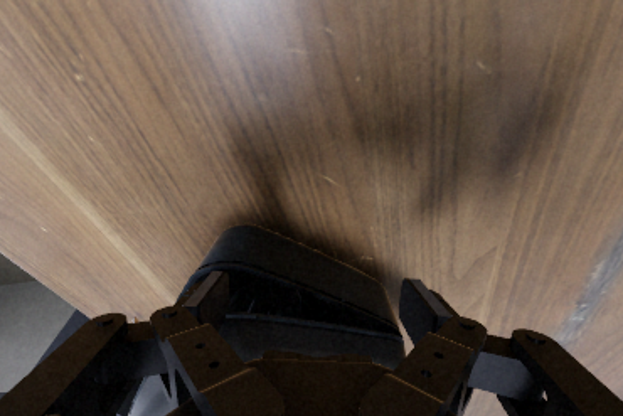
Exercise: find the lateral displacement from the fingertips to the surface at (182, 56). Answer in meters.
0.062 m to the left
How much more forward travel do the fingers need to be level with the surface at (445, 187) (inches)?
Approx. 1.6 in
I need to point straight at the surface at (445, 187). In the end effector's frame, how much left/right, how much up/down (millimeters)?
78 mm to the right, 47 mm up
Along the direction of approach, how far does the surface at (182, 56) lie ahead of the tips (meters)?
Approx. 0.015 m
